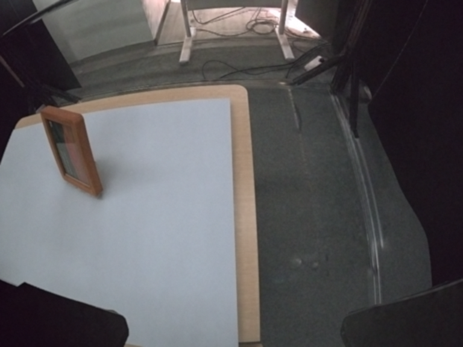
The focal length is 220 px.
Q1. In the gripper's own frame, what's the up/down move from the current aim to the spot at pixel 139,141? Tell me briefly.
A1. Approximately 9.5 centimeters up.

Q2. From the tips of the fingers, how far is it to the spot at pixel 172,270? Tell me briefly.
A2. roughly 31.0 centimeters

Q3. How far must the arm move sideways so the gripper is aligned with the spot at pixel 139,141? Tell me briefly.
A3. Should be 19.5 centimeters left.

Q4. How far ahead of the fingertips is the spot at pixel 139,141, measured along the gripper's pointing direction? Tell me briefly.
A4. Still 38.4 centimeters.

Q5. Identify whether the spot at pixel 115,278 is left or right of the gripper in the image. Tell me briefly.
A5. Left, I think.

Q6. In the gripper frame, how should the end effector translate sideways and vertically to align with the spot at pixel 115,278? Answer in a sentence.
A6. Move the gripper 20.7 centimeters left and 15.3 centimeters down.

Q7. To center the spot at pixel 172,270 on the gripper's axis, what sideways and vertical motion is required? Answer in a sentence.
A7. Aligning the claw with the spot at pixel 172,270 in the end effector's frame takes 9.9 centimeters left and 12.8 centimeters down.

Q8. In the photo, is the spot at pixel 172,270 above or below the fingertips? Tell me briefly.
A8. The spot at pixel 172,270 appears above the fingertips in the photo.

